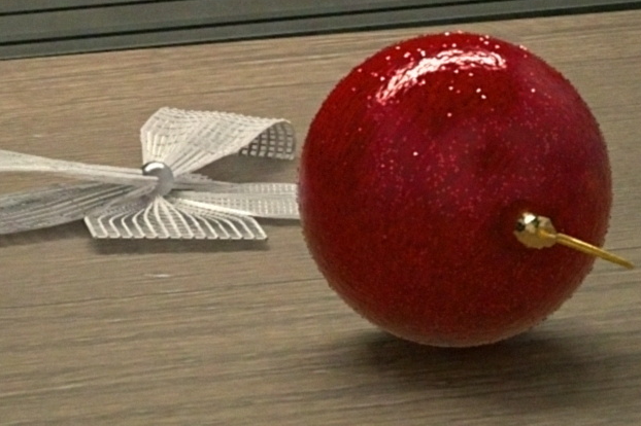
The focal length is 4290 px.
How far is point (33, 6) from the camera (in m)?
0.868
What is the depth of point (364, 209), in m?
0.583
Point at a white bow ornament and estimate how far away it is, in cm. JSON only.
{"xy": [192, 211], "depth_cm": 68.3}
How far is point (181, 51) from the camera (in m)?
0.818
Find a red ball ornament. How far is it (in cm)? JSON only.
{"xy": [495, 165], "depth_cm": 57.9}
